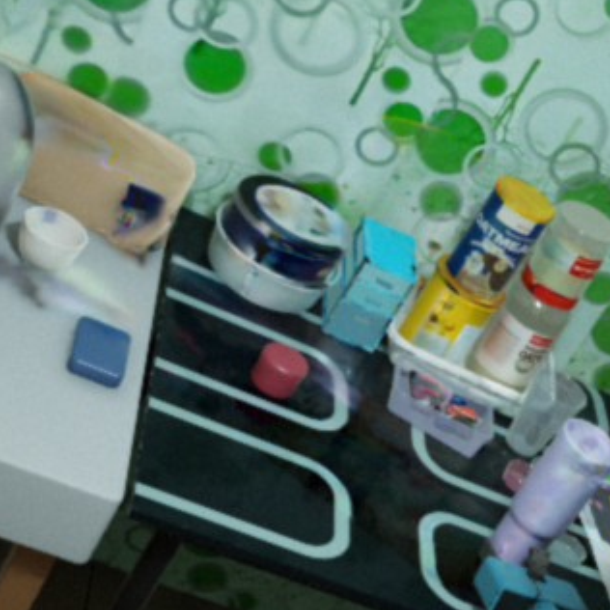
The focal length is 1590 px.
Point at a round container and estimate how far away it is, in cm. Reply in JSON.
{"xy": [257, 271], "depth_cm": 238.2}
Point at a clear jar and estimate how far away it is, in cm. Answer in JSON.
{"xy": [574, 257], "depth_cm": 246.1}
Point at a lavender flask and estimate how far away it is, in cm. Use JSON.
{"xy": [570, 491], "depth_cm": 212.3}
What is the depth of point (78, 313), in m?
2.201
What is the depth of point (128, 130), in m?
2.365
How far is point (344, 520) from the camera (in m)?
2.139
